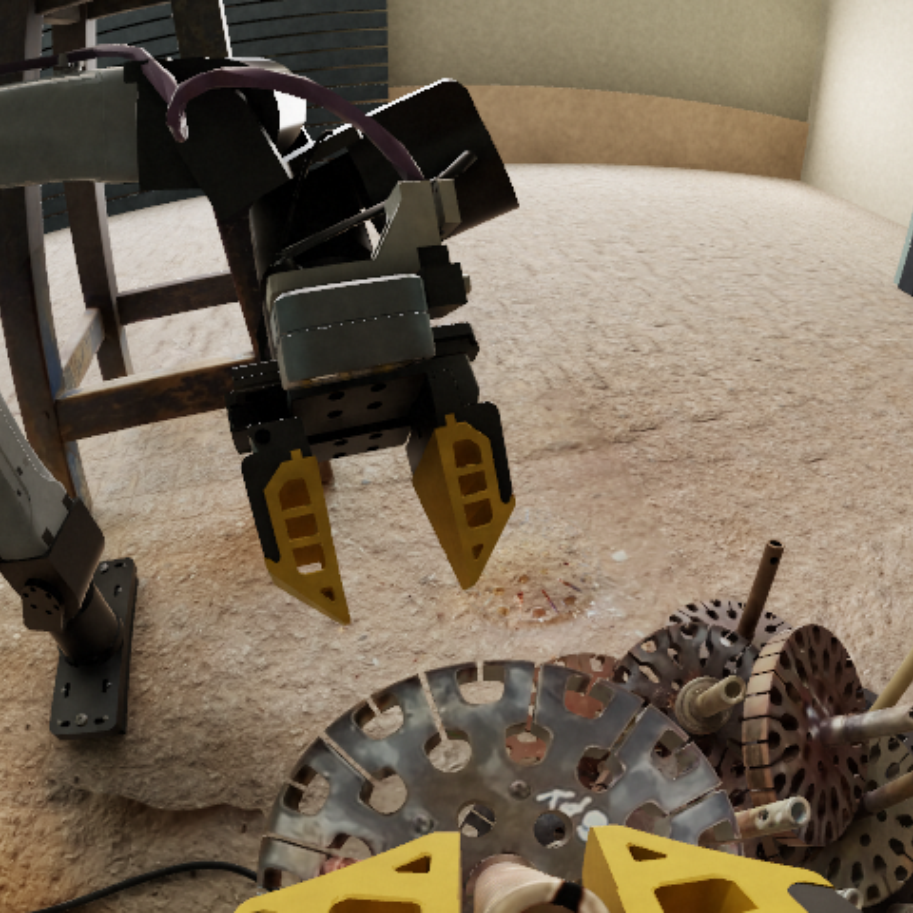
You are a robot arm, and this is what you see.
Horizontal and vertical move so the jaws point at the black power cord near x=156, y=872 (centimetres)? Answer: left: 23.6, then down: 28.1
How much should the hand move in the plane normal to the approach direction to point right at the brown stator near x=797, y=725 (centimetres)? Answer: right: 17.2, then down: 12.8
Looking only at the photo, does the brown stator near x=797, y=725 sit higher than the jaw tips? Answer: yes
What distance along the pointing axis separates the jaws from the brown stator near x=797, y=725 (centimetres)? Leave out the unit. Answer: 16.7
